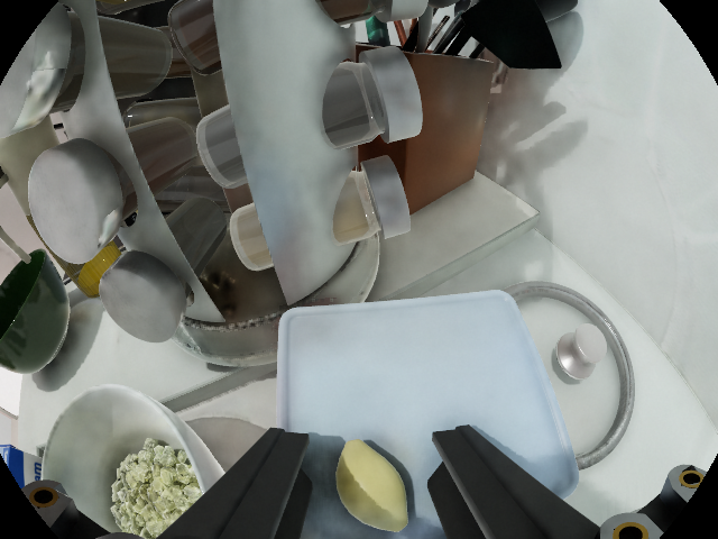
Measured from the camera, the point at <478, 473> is 5 centimeters away.
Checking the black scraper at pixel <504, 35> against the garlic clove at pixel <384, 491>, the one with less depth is the garlic clove.
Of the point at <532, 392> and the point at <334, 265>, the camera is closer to the point at <532, 392>.
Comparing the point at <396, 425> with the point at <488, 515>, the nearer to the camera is the point at <488, 515>.
